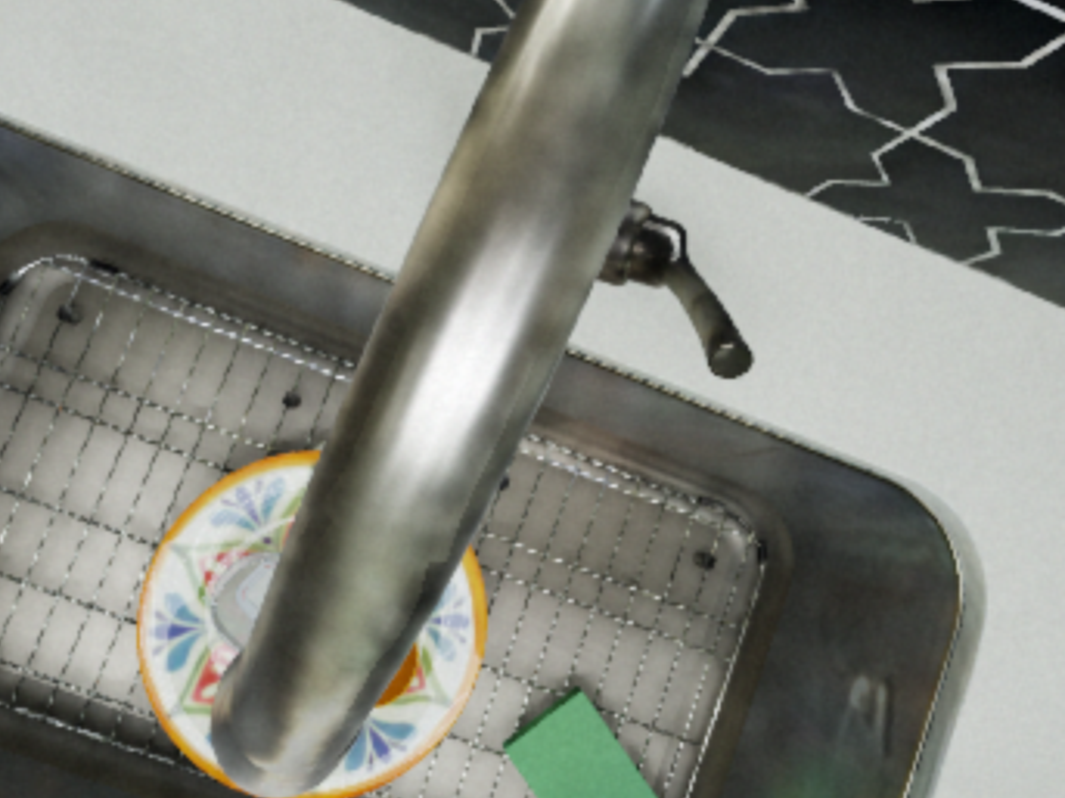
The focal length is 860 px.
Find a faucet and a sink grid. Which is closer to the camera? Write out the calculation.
Faucet: at (408, 411), depth: about 10.7 cm
Sink grid: at (69, 312), depth: about 67.4 cm
Comparison: 10.7 < 67.4
Answer: faucet
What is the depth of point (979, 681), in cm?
50.6
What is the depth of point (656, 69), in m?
0.111
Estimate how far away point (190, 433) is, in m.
0.703
